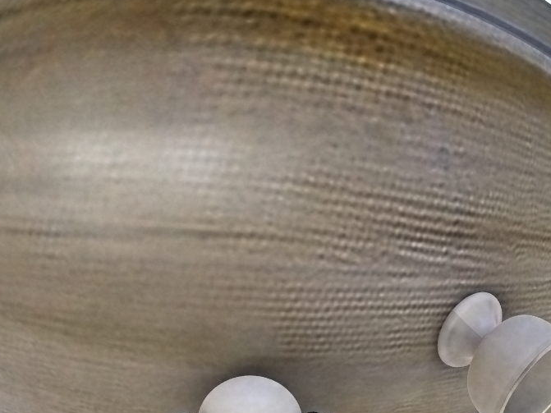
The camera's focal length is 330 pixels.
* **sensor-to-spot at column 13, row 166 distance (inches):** 4.3
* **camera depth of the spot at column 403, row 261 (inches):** 5.3
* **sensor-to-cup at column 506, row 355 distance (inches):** 3.8
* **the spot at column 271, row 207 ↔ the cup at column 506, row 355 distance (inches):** 4.3
